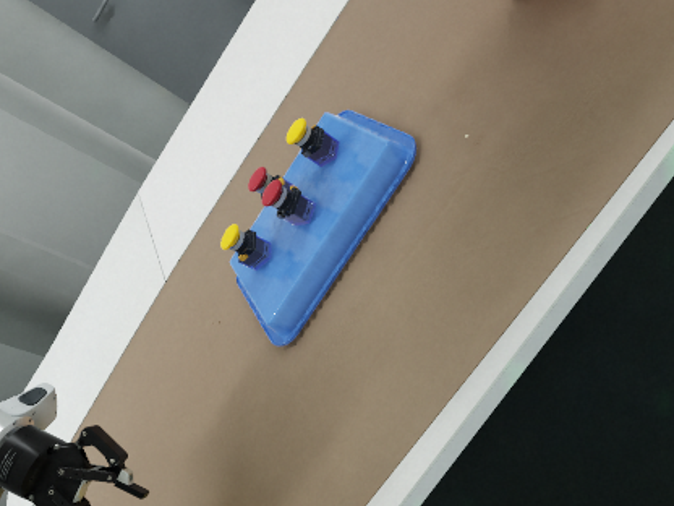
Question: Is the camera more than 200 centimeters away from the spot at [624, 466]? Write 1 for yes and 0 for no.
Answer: 0

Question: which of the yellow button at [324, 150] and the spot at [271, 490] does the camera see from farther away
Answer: the yellow button at [324, 150]

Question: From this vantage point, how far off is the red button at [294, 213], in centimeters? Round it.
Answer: 76 centimeters

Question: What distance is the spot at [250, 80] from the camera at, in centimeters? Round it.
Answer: 137 centimeters

